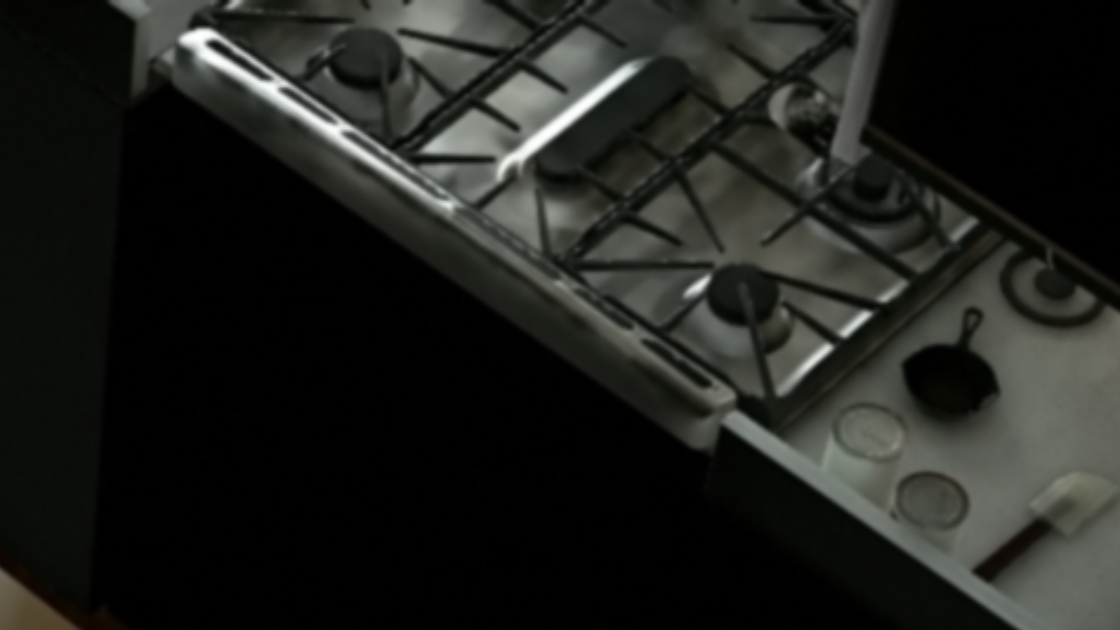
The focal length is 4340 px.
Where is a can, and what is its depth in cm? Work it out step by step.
Position in the image: (925, 515)
Opposite edges: (900, 484), (962, 525)
Size in pixels = sqrt((962 - 900)^2 + (525 - 484)^2) = 74 px
True size: about 7.3 cm
Distance from the camera = focal length * true size / size in pixels = 4340 * 7.3 / 74 = 428.1 cm
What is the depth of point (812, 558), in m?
4.167
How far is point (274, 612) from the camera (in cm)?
494.7
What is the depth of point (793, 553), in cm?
418.3
